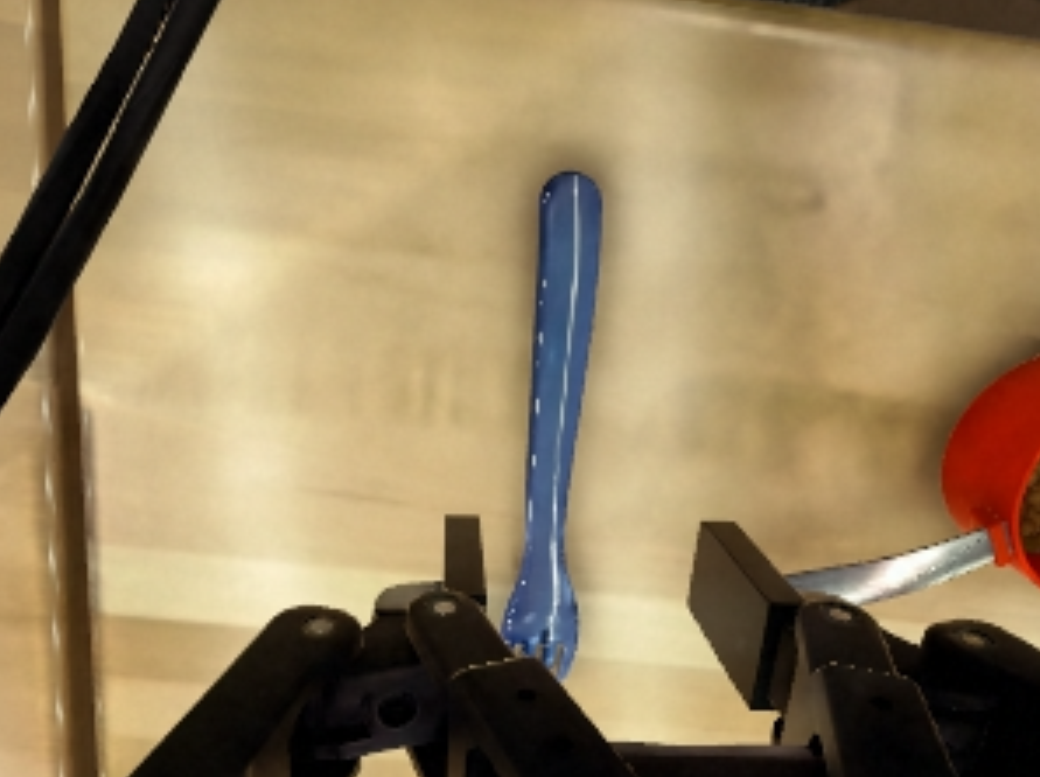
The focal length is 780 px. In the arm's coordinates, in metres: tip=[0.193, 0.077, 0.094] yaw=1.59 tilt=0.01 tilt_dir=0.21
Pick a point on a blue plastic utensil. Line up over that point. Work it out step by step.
Blue plastic utensil: pixel (565, 232)
Going straight down, the gripper lands at: (535, 441)
Offset right in the picture ≈ 0.003 m
Offset up in the picture ≈ 0.064 m
Picture right, in the arm's axes = (cos(yaw), sin(yaw)) = (cos(1.59), sin(1.59)) = (-0.019, 1.000)
Picture up, in the arm's axes = (-sin(yaw), cos(yaw)) = (-1.000, -0.019)
Move = offset right * picture right + offset up * picture up = 0.003 * (-0.019, 1.000) + 0.064 * (-1.000, -0.019) = (-0.064, 0.002) m
Target = tip + move = (0.193, 0.077) + (-0.064, 0.002) = (0.129, 0.079) m
Length of the move = sqrt((-0.064)^2 + 0.002^2) = 0.064 m
Lined up before moving (within 0.02 m)? 0.064 >= 0.02, so no
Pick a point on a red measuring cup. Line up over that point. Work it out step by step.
Red measuring cup: pixel (982, 460)
Going straight down, the gripper lands at: (535, 441)
Offset right in the picture ≈ 0.133 m
Offset up in the picture ≈ 0.002 m
Picture right, in the arm's axes = (cos(yaw), sin(yaw)) = (cos(1.59), sin(1.59)) = (-0.019, 1.000)
Picture up, in the arm's axes = (-sin(yaw), cos(yaw)) = (-1.000, -0.019)
Move = offset right * picture right + offset up * picture up = 0.133 * (-0.019, 1.000) + 0.002 * (-1.000, -0.019) = (-0.005, 0.133) m
Target = tip + move = (0.193, 0.077) + (-0.005, 0.133) = (0.188, 0.210) m
Length of the move = sqrt((-0.005)^2 + 0.133^2) = 0.133 m
Lined up before moving (within 0.02 m)? 0.133 >= 0.02, so no
